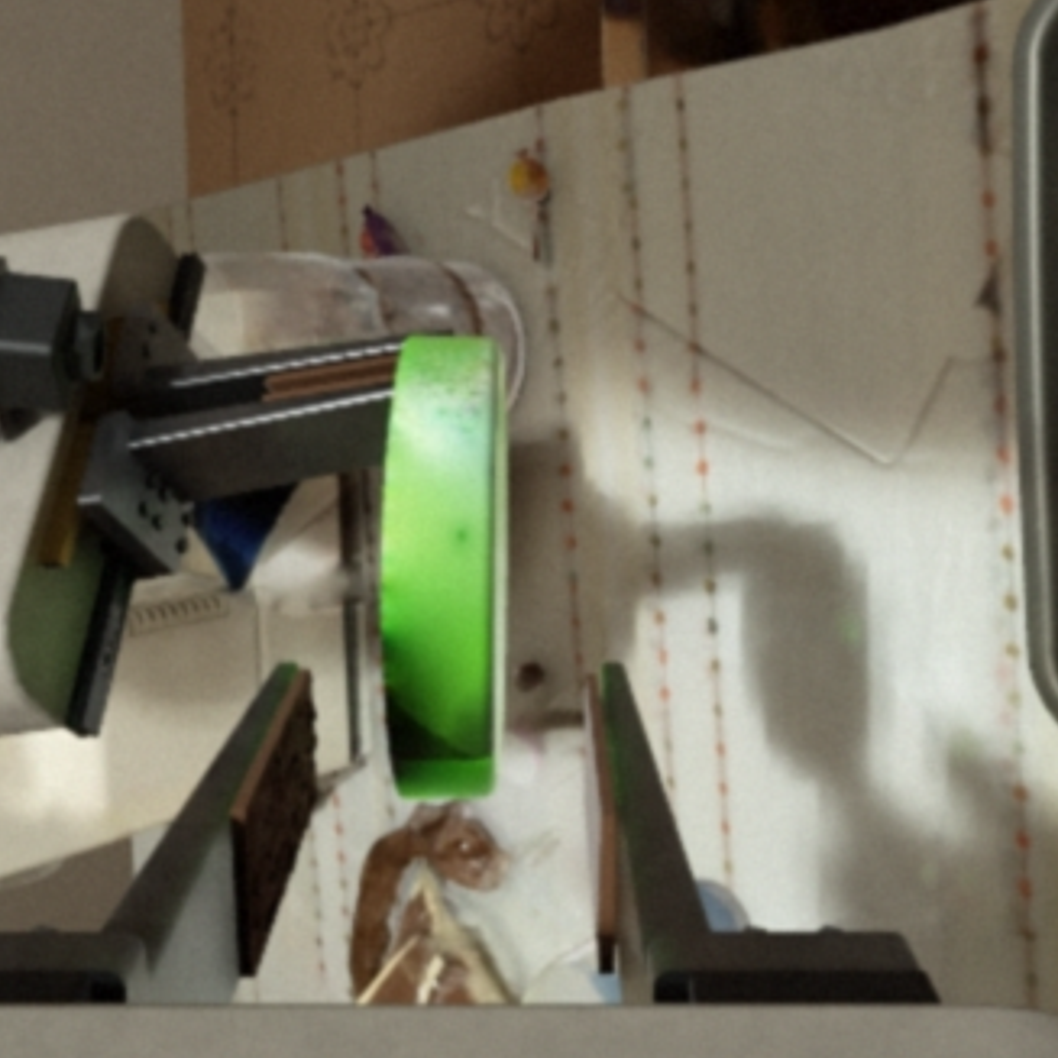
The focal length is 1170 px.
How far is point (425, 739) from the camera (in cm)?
21.9
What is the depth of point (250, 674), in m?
0.789
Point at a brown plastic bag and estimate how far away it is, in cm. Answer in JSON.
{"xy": [438, 842], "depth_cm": 76.7}
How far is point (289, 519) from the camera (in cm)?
80.6
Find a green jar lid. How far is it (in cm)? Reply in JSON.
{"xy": [454, 758], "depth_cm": 22.3}
